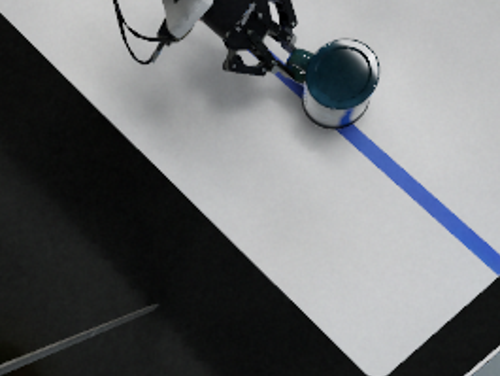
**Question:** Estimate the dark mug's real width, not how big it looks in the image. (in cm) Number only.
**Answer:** 11

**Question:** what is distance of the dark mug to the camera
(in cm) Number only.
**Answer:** 59

